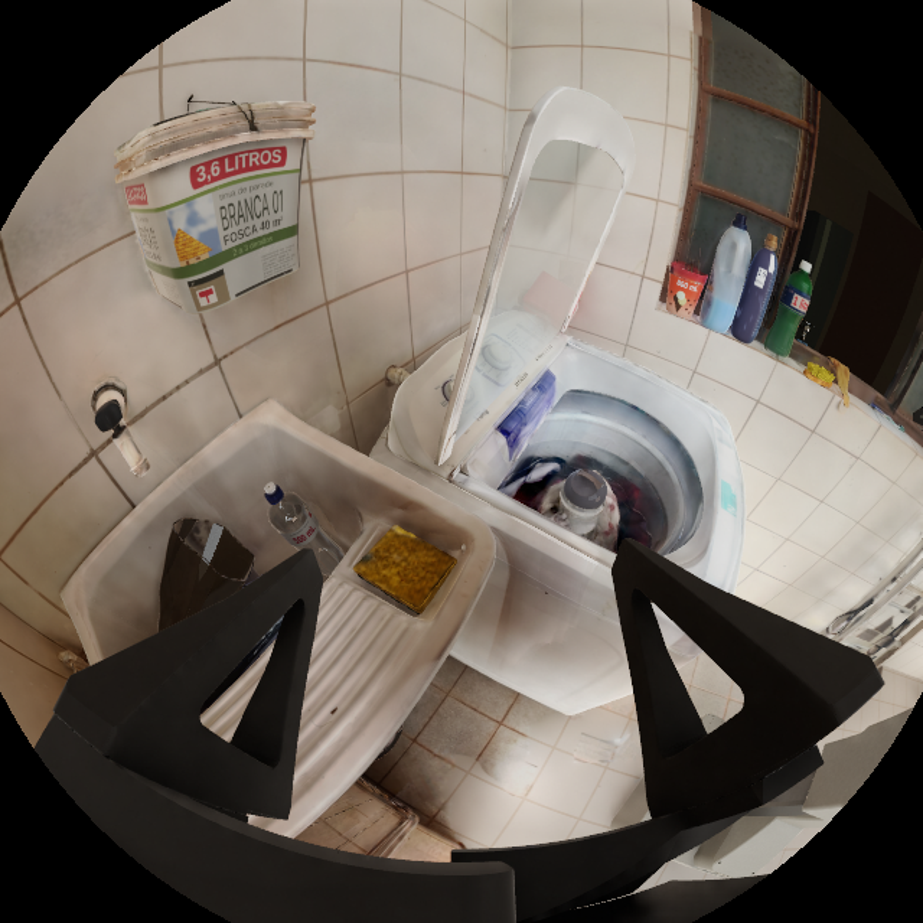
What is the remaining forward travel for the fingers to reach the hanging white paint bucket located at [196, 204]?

174mm ahead.

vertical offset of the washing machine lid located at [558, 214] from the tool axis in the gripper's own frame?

Roughly 164mm up.

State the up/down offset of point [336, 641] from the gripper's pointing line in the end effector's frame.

About 249mm down.

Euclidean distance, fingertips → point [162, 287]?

398mm, roughly.

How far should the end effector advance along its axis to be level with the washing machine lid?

393mm from the fingertips.

